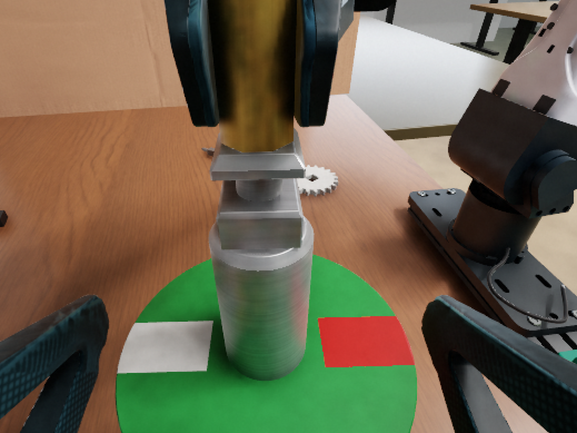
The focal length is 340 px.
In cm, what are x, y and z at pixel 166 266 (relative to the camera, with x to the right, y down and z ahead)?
(-13.0, 5.3, 35.7)

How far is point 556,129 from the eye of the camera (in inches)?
9.77

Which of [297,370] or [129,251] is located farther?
[129,251]

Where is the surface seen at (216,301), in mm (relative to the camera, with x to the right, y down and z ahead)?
(-21, 24, 97)

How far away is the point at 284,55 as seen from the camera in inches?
1.72

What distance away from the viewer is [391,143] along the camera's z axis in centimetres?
60.7

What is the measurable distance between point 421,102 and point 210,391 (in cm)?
84.5

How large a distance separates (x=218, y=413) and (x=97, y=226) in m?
0.400

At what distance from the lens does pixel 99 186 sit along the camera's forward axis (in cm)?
47.7

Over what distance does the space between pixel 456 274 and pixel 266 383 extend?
33.4 cm

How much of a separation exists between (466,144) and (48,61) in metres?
0.736

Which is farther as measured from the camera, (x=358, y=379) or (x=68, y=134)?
(x=68, y=134)

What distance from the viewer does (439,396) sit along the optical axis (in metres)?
0.263

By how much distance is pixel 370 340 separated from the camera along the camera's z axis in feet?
0.290

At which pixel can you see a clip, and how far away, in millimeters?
(0,220), 395 millimeters

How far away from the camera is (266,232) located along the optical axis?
0.057 m

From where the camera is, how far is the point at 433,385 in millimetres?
269

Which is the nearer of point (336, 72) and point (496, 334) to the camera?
point (496, 334)
